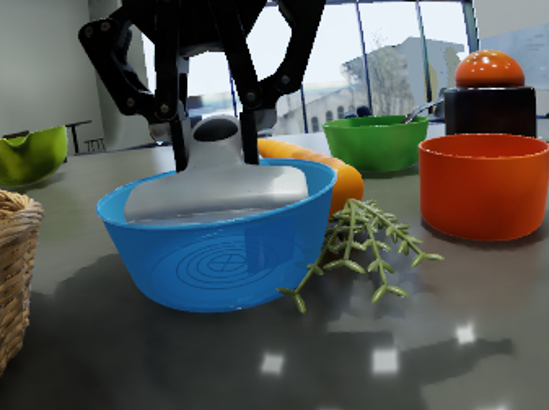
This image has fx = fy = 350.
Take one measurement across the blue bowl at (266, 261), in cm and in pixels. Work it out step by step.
Real size: about 8.9 cm
Edge pixels: (117, 252), (327, 223)
Size in the image = sqrt((327 - 117)^2 + (252 - 223)^2) = 212 px
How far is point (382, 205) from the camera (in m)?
0.234
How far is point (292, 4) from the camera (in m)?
0.158
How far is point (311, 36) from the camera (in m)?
0.160
